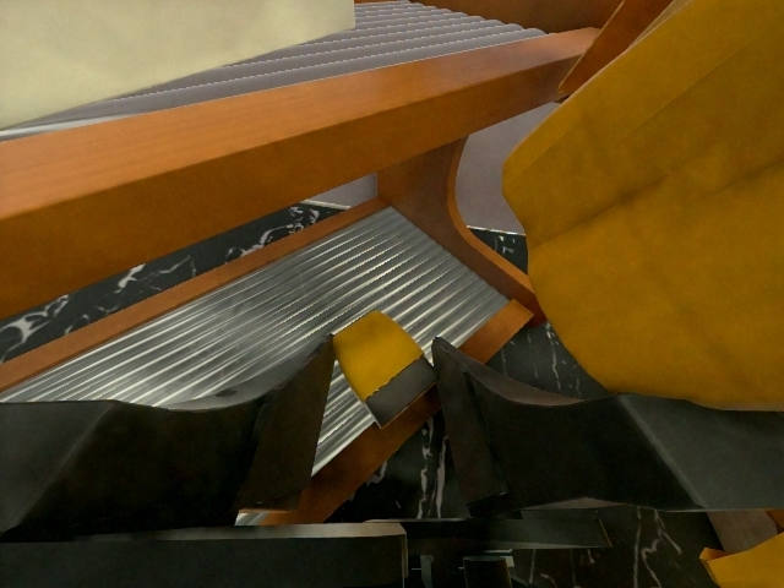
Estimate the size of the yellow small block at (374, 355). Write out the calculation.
True size ≈ 5.4 cm
Edge pixels: (350, 324), (412, 403)
Size in pixels = √((412 - 350)² + (403 - 324)²) = 100 px
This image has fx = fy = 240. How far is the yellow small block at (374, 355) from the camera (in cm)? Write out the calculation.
Depth = focal length × true size / size in pixels = 240 × 5.4 / 100 = 13.0 cm
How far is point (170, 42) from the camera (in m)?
0.049
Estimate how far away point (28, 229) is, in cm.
2.3
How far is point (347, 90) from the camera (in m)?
0.043
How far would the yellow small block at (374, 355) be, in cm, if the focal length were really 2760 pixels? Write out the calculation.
Depth = focal length × true size / size in pixels = 2760 × 5.4 / 100 = 149.0 cm
